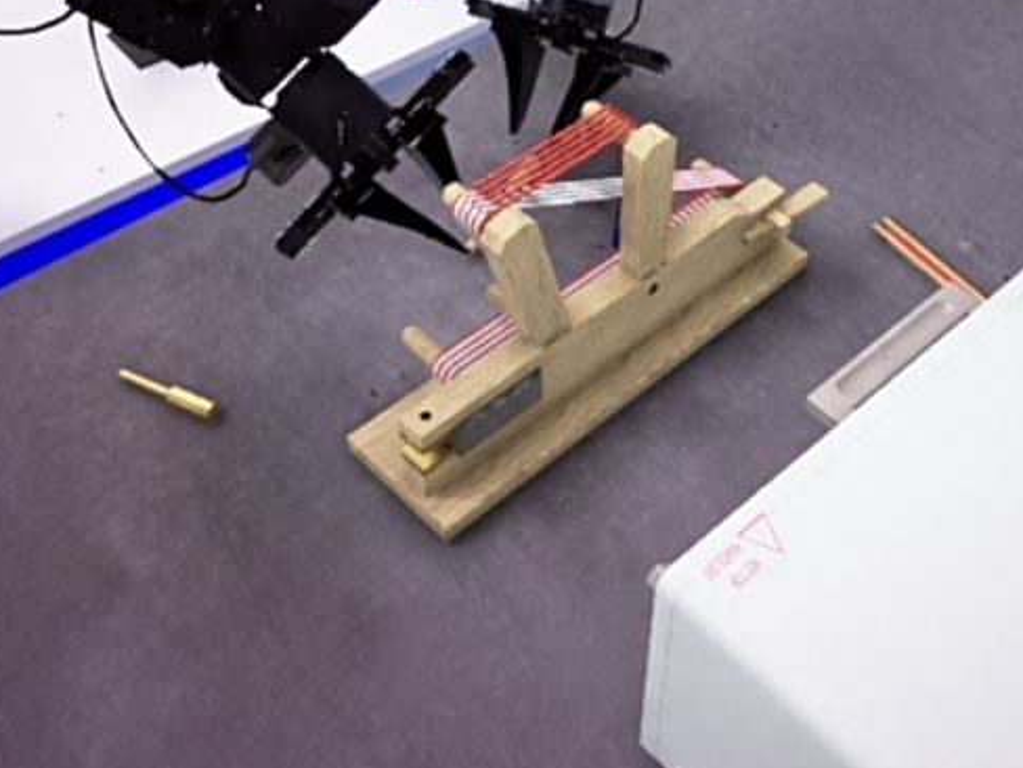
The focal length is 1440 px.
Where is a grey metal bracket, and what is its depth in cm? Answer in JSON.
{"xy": [468, 439], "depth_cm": 90.3}
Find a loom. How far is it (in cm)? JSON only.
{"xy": [590, 372], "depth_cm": 99.0}
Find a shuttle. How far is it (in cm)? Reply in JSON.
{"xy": [938, 273], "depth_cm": 110.4}
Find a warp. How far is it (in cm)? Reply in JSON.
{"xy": [479, 221], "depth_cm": 85.4}
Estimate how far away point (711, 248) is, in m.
1.028
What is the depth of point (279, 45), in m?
0.849
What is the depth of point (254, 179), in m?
1.135
